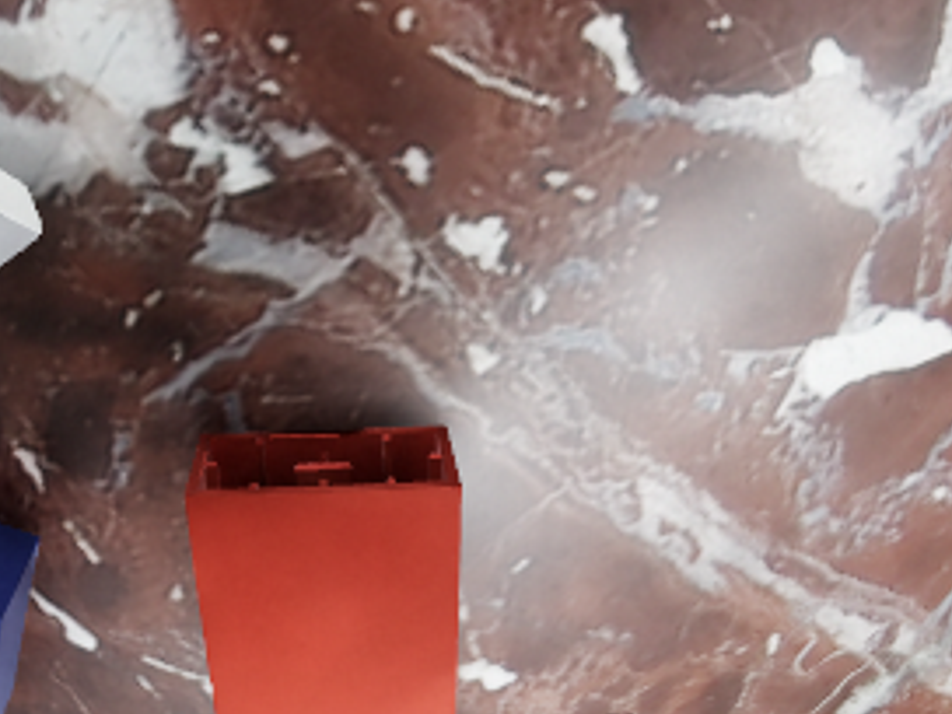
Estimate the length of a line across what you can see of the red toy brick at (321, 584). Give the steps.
Real size ≈ 3.2 cm
Opposite edges: (196, 589), (458, 579)
Size in pixels = sqrt((458 - 196)^2 + (589 - 579)^2) = 262 px
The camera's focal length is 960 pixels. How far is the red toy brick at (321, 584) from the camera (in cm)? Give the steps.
Depth = focal length * real size / size in pixels = 960 * 3.2 / 262 = 11.7 cm
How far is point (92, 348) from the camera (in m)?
0.118
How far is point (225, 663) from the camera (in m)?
0.112
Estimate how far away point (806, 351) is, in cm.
12.0
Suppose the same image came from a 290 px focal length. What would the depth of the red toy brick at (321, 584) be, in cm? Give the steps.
Depth = focal length * real size / size in pixels = 290 * 3.2 / 262 = 3.5 cm
